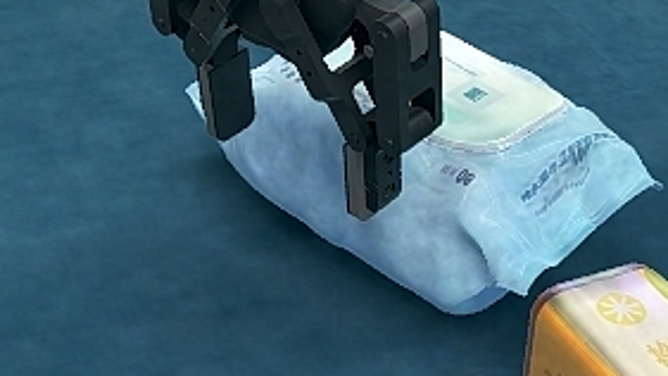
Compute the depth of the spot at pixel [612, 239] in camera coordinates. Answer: 78.0 centimetres
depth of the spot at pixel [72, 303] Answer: 72.4 centimetres
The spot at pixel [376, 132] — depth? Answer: 64.5 centimetres
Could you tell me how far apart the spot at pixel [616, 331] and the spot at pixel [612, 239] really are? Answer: 15.6 centimetres
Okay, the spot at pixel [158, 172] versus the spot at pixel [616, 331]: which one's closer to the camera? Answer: The spot at pixel [616, 331]
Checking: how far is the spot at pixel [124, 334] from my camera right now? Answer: 70.8 centimetres
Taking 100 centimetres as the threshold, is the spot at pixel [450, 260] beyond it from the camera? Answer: No
